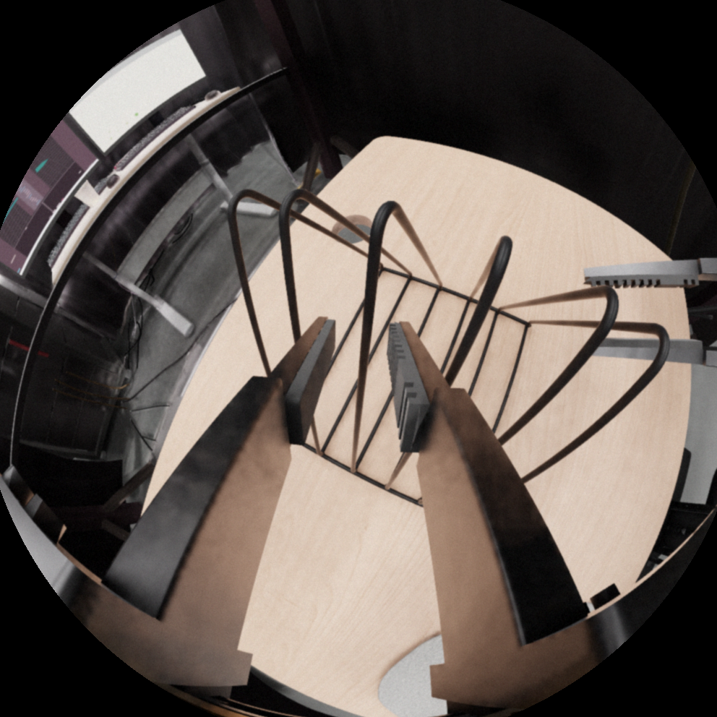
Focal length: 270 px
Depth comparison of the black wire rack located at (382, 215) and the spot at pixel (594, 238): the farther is the spot at pixel (594, 238).
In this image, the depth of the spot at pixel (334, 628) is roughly 16.2 cm.
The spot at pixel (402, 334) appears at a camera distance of 8.3 cm.
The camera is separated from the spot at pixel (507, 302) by 23.0 cm.
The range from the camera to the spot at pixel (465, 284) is 24.3 cm.
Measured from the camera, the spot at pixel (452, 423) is 3.5 cm away.
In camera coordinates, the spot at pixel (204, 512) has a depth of 1.9 cm.
